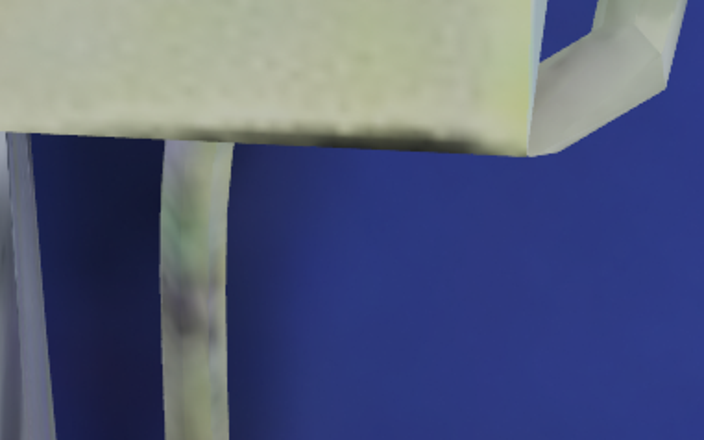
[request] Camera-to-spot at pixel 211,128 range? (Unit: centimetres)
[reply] About 31.6 cm
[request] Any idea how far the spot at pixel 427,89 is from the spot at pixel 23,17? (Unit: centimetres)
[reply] About 3.6 cm
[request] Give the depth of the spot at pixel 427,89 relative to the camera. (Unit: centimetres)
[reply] About 31.1 cm
